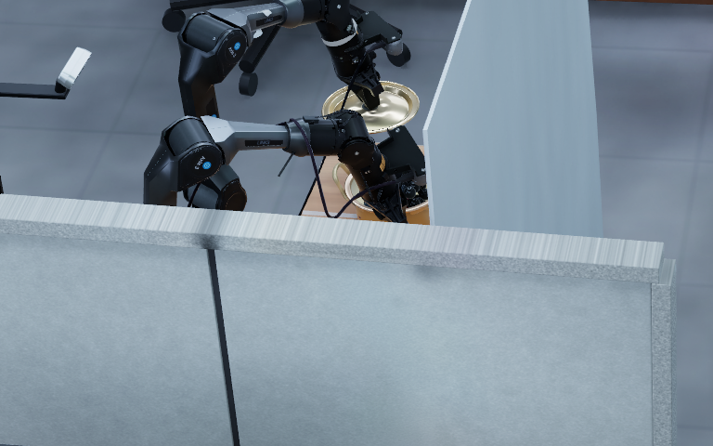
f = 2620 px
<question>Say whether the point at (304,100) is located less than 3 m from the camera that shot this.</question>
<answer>No</answer>
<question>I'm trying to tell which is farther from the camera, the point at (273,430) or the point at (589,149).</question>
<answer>That would be the point at (589,149).</answer>
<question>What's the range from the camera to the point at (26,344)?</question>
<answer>I'd estimate 3.53 m.</answer>
